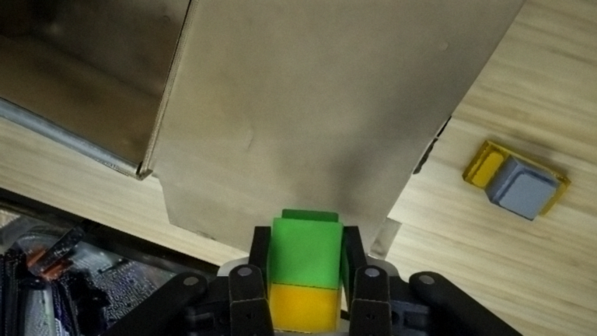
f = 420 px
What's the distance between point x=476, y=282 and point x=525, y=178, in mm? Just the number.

117

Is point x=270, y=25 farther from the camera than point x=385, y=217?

No.

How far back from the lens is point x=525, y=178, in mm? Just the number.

269

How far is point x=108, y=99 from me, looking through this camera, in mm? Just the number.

277

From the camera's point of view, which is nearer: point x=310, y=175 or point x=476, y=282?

point x=310, y=175

